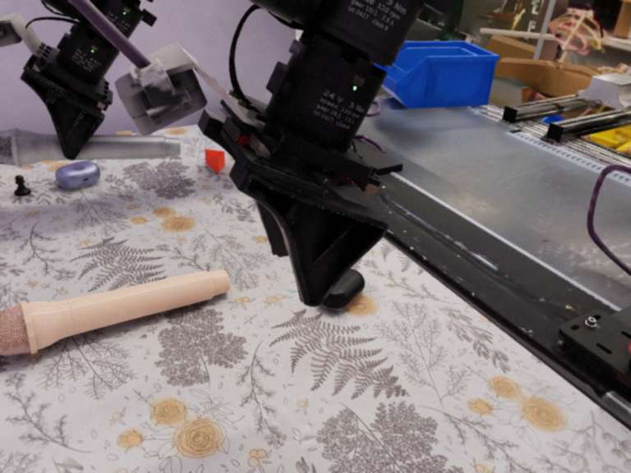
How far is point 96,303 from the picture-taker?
55.4 cm

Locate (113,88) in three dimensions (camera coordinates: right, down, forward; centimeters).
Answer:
(-37.6, -27.6, 104.7)

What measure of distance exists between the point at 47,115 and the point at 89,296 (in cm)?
58.7

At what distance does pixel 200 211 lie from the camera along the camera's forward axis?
806mm

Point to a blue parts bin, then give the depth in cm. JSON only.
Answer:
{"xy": [457, 71], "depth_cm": 124.4}

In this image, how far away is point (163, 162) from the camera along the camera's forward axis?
950 mm

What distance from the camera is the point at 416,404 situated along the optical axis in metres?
0.510

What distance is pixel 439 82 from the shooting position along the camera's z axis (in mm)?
1245

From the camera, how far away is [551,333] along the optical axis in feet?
1.985

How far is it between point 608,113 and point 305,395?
101.6 cm

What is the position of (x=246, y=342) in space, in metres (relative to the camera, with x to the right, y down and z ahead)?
(-0.070, 0.108, 0.570)

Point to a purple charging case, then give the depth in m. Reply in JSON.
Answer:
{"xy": [71, 173], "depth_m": 0.834}

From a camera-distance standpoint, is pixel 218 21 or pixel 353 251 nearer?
pixel 353 251

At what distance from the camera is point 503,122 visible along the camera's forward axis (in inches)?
47.43

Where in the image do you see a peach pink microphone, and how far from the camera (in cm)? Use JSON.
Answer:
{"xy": [104, 309], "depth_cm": 55.6}

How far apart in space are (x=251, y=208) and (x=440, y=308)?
0.322 metres

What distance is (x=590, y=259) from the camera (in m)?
0.735

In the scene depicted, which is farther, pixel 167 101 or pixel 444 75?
pixel 444 75

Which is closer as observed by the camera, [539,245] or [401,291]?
[401,291]

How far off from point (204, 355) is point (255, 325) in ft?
0.216
